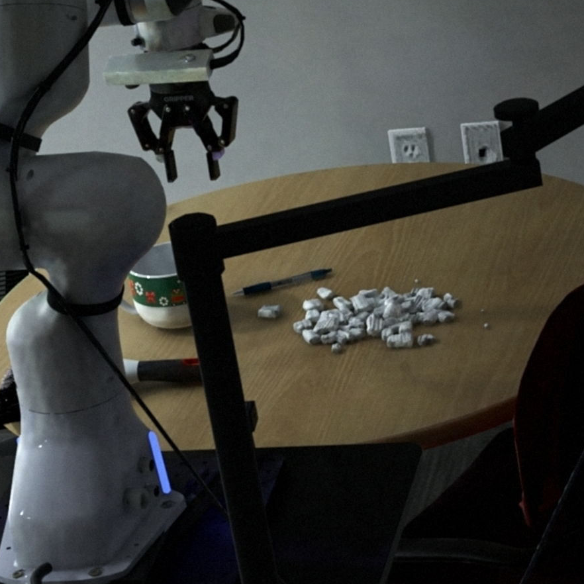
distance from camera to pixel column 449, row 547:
8.6 ft.
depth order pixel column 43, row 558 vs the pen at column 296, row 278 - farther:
The pen at column 296, row 278.
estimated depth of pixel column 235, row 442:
6.2 ft.
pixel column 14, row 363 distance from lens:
7.4 ft.
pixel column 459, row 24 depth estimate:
13.5 ft.
